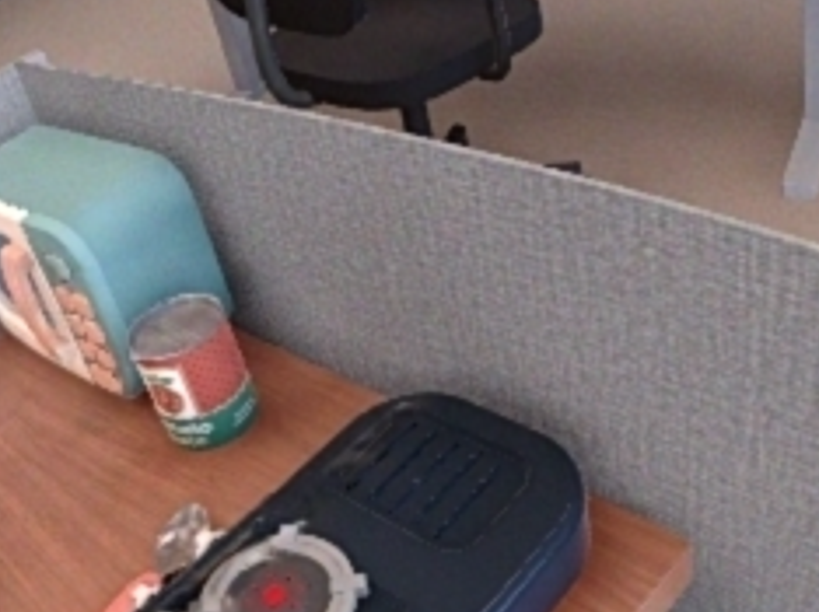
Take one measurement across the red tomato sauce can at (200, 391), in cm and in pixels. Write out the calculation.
Real span ≈ 6.1 cm
Edges: (161, 412), (244, 370)
Span in pixels = √((244 − 161)² + (412 − 370)²) = 93 px
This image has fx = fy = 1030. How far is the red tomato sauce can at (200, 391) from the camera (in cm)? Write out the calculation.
Depth = focal length × real span / span in pixels = 1030 × 6.1 / 93 = 67.6 cm
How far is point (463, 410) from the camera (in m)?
0.581
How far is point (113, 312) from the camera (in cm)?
66.7
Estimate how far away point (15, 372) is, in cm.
80.2
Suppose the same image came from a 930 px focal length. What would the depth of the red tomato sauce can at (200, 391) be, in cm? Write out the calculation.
Depth = focal length × real span / span in pixels = 930 × 6.1 / 93 = 61.0 cm
